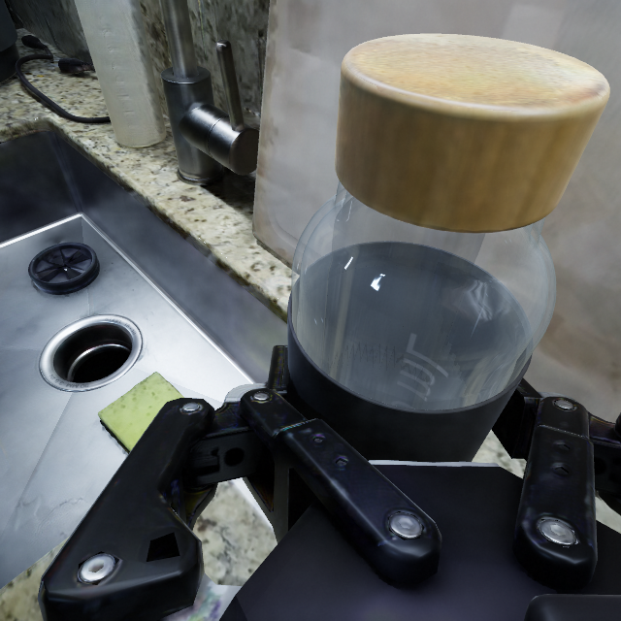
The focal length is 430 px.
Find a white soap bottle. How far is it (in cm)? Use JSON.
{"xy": [127, 77], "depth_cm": 46.4}
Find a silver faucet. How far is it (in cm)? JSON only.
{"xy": [178, 49], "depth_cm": 39.3}
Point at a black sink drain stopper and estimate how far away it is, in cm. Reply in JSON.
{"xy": [44, 265], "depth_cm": 58.3}
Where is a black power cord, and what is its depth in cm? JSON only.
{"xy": [32, 43], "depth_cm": 72.9}
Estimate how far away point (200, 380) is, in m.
0.488
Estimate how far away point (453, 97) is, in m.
0.067
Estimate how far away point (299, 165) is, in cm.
33.0
